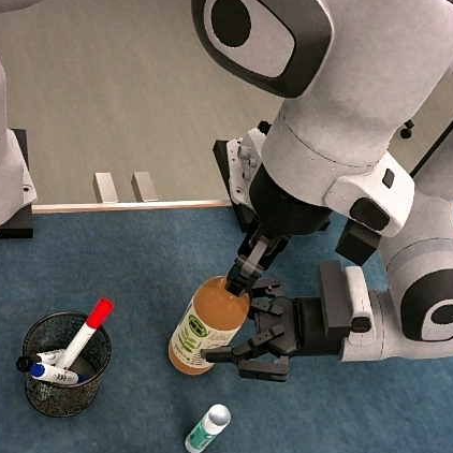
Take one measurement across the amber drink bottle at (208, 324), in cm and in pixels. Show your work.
Physical size ≈ 6.2 cm
Edges: (186, 309), (229, 340)
Size in pixels = √((229 - 186)² + (340 - 309)²) = 53 px
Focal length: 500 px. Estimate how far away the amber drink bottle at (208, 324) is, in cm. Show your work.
Depth = focal length × physical size / size in pixels = 500 × 6.2 / 53 = 58.5 cm
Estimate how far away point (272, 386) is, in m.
0.698
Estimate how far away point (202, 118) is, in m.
2.251
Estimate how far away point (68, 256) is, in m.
0.718
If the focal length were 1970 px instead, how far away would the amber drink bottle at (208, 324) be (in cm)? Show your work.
Depth = focal length × physical size / size in pixels = 1970 × 6.2 / 53 = 230.5 cm
